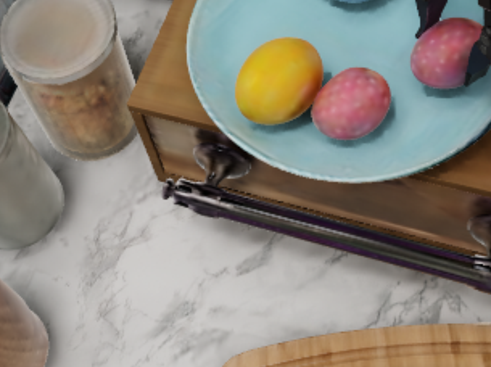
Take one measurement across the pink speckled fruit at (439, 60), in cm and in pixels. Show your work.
True size: about 5.3 cm
Endpoints: (431, 86), (454, 17)
Size in the image = sqrt((454 - 431)^2 + (86 - 17)^2) = 73 px
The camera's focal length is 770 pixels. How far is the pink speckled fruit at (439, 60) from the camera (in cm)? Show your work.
Distance = focal length * true size / size in the image = 770 * 5.3 / 73 = 55.9 cm
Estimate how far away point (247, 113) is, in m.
0.56
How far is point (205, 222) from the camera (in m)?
0.71
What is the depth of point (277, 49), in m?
0.55
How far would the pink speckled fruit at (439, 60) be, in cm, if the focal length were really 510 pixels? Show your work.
Distance = focal length * true size / size in the image = 510 * 5.3 / 73 = 37.0 cm
